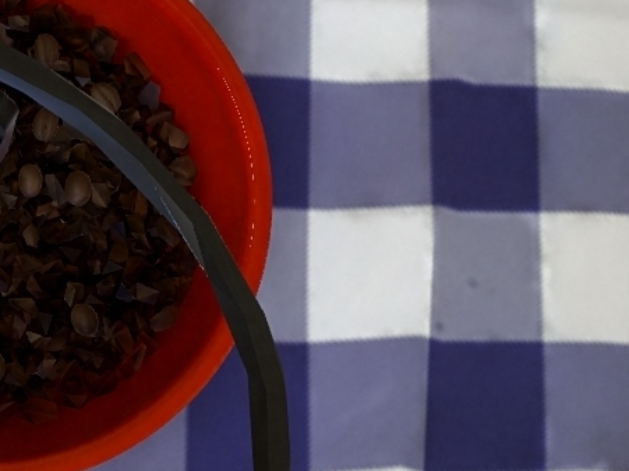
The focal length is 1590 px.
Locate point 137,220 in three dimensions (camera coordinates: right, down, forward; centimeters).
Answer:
(-5.4, -0.4, 48.0)

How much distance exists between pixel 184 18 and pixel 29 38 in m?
0.055

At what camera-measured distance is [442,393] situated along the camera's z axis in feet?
1.735

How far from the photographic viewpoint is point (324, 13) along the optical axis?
0.531 meters

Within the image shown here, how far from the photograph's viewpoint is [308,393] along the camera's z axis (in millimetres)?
518

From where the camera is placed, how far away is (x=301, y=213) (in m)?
0.523

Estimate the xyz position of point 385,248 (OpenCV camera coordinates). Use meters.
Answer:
(0.024, 0.004, 0.529)

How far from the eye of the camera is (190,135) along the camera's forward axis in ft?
1.604

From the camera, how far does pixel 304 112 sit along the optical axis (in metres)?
0.526

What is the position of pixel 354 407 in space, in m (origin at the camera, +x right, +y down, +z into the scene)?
(0.013, 0.056, 0.521)

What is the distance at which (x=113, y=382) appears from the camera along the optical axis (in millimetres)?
474

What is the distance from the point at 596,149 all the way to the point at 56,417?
20.9 centimetres

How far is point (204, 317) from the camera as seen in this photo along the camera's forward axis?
0.467 metres

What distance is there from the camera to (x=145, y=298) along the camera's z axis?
1.569 feet
